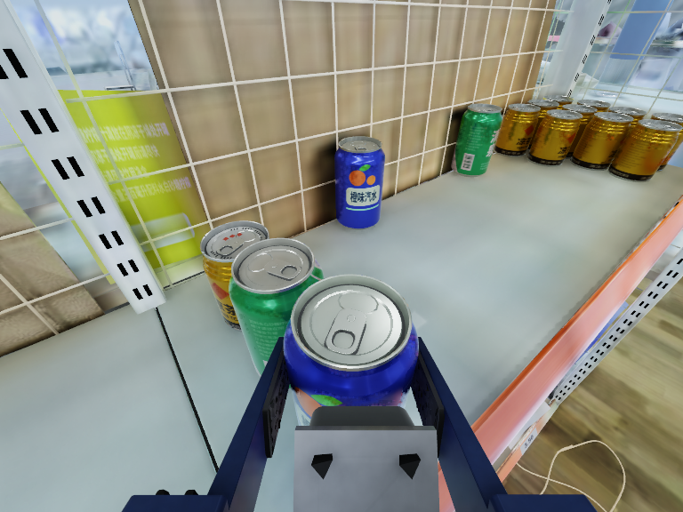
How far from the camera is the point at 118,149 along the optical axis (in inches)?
11.55

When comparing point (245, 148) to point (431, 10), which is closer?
point (245, 148)

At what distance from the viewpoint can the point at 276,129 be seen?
355 millimetres

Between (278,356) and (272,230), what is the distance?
0.286m

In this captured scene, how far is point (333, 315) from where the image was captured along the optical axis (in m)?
0.144

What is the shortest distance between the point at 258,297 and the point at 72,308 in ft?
0.869

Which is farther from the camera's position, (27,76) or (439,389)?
(27,76)

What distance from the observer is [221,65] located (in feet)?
0.966

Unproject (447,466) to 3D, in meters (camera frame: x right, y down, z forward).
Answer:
(0.040, 0.079, 0.114)

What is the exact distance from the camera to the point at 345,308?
14.7 cm

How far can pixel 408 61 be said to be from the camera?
42.8cm

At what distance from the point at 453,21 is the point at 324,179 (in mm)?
304

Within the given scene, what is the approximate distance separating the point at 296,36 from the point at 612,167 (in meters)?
0.611

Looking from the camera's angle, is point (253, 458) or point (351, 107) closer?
point (253, 458)

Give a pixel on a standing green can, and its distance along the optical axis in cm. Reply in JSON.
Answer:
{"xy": [475, 154], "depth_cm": 53.2}

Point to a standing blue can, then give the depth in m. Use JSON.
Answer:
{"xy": [353, 205], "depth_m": 0.402}

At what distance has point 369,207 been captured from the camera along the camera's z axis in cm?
40.6

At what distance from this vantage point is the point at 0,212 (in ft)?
0.806

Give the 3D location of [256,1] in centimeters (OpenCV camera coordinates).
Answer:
(-8.1, -24.4, 28.9)
